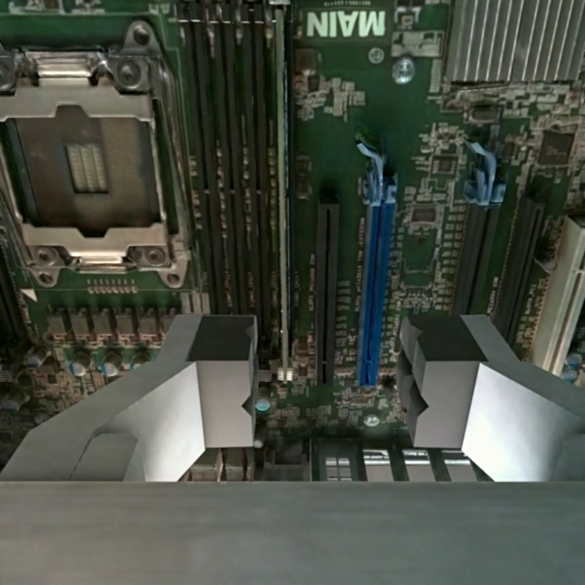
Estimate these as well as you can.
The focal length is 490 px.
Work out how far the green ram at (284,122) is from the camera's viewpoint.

around 165 mm

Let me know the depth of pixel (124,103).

around 177 mm

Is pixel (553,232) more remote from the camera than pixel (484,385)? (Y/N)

Y

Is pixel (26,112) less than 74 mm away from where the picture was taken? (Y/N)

N

